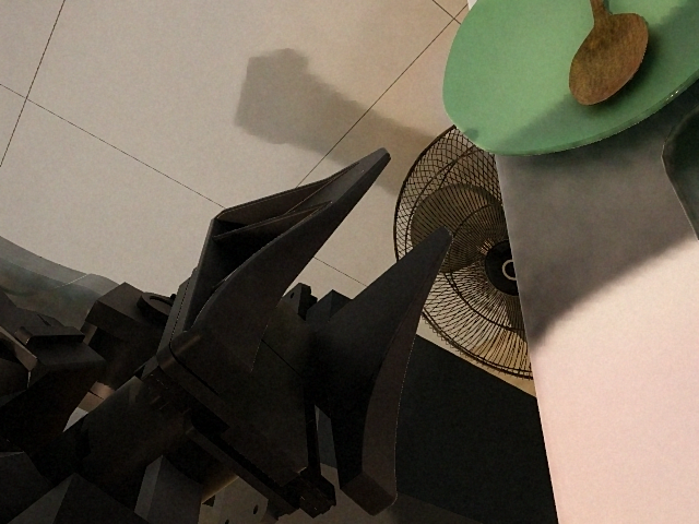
Of the floor fan at (498,276) and the spoon at (592,61), which lies nearer to the camera?

The spoon.

Can you tell how far point (431,241) is from the camera?

~0.257 m.

Check whether the distance from the camera to point (102,455) is below 0.1 m.

Nope.

distance from camera to point (23,225)?

~1.366 m.

